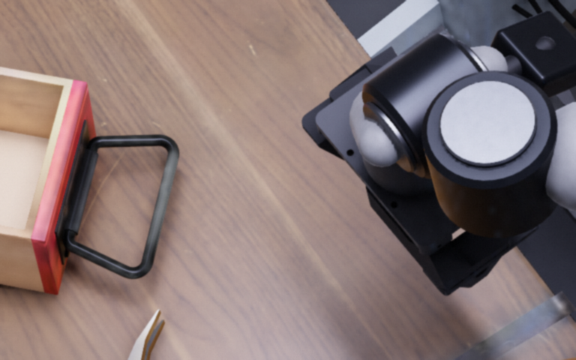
| the drawer at [41, 187]–the point at [274, 322] distance | 0.18 m |
| lens-to-point at [283, 87] distance | 1.55 m |
| front-most of the point at [518, 114], the drawer at [41, 187] | the point at [518, 114] |
| Euclidean the point at [281, 230]–the point at [500, 349] | 0.17 m |
